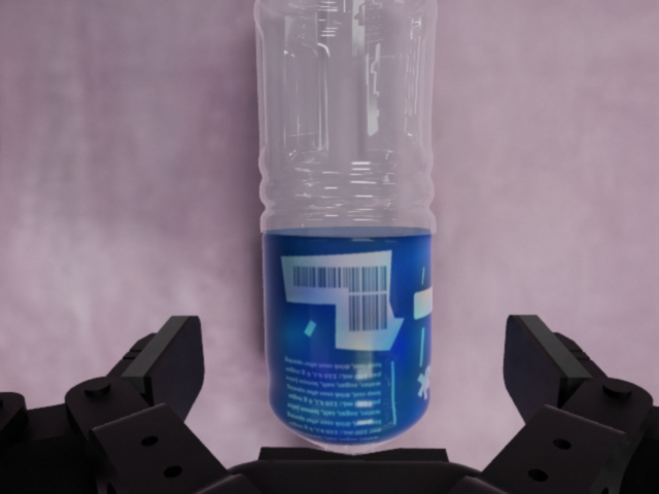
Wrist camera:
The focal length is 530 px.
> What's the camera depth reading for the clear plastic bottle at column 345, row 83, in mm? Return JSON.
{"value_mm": 162}
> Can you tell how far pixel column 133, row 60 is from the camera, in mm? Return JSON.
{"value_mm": 226}
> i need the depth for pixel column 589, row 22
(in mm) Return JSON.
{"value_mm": 218}
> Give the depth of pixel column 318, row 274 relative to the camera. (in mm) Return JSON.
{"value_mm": 168}
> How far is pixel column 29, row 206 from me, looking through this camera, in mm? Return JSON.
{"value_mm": 232}
